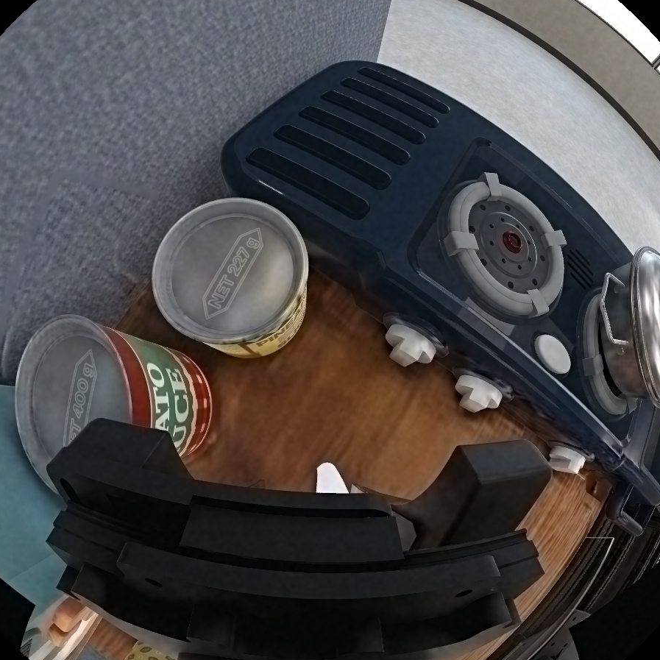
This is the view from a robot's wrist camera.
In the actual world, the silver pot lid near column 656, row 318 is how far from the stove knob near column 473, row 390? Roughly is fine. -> About 11 cm
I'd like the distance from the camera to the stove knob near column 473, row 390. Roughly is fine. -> About 14 cm
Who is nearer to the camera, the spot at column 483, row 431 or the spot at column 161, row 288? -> The spot at column 161, row 288
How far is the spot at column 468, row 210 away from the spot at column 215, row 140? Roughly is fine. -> About 15 cm
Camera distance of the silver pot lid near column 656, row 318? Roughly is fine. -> About 9 cm
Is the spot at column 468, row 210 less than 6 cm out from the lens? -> No
